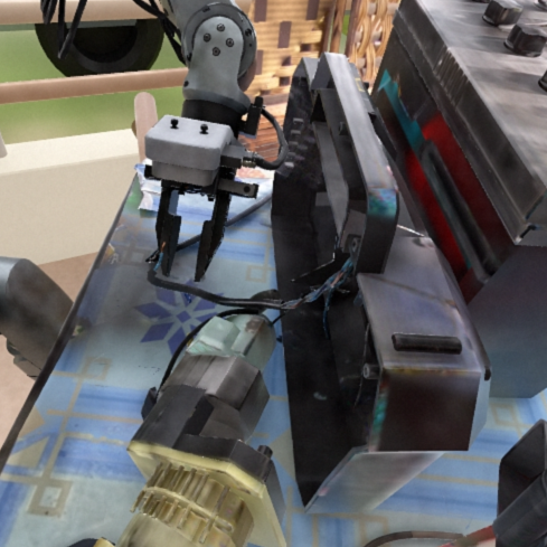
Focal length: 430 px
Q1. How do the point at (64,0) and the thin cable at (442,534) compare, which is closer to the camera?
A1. thin cable at (442,534)

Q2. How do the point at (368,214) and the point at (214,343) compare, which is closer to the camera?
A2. point at (368,214)

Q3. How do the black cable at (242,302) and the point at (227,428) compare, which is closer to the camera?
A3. point at (227,428)

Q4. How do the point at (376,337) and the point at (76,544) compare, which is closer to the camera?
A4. point at (376,337)

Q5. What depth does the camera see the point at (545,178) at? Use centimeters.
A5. 20.7

